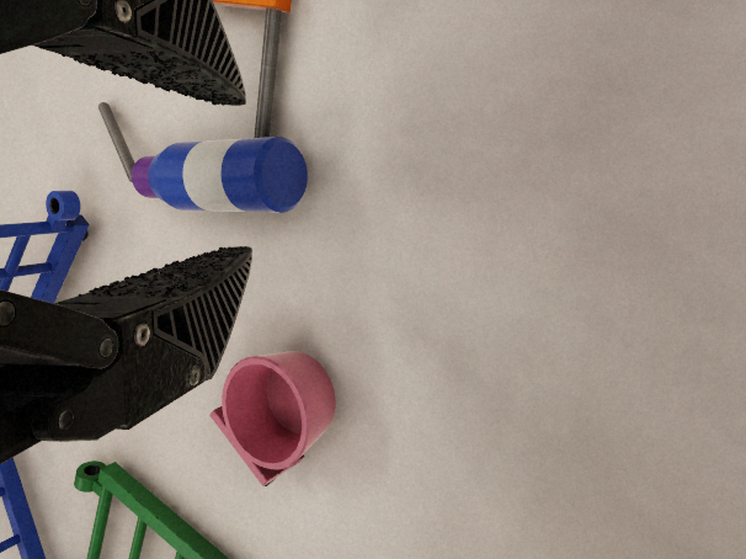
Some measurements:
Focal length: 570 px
[INFO] foreground pick, the bottle vs the bowl: the bottle
[INFO] gripper opening for the bowl: 5 centimeters
